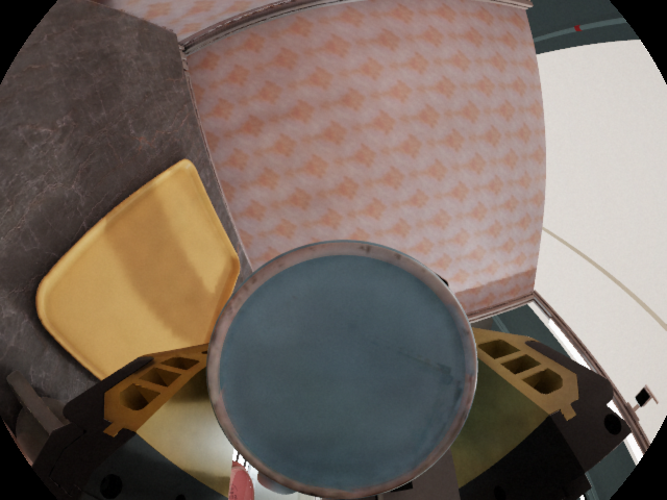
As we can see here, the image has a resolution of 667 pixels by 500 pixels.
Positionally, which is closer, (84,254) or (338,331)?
(338,331)

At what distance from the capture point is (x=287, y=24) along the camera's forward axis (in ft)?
1.464

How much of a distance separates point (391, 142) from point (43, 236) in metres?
0.660

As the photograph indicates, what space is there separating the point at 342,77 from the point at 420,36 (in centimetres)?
22.9

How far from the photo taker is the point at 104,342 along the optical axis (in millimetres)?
184

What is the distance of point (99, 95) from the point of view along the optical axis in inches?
7.58

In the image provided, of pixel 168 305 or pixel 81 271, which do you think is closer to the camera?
pixel 81 271

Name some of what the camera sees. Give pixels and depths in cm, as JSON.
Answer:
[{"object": "light blue mug", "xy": [347, 347], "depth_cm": 4.7}]

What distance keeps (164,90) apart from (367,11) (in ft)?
1.618

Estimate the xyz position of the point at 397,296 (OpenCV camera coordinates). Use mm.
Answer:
(13, 9, 50)

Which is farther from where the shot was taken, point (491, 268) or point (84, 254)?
point (491, 268)

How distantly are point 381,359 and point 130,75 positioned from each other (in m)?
0.486

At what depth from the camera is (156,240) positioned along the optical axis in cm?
31.0

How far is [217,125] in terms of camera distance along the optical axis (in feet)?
1.817

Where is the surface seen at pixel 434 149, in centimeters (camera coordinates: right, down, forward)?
(25.4, -25.4, 58.0)

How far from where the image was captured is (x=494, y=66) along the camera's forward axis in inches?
18.17

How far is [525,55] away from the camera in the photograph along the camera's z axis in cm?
43.0

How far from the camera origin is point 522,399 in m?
0.040
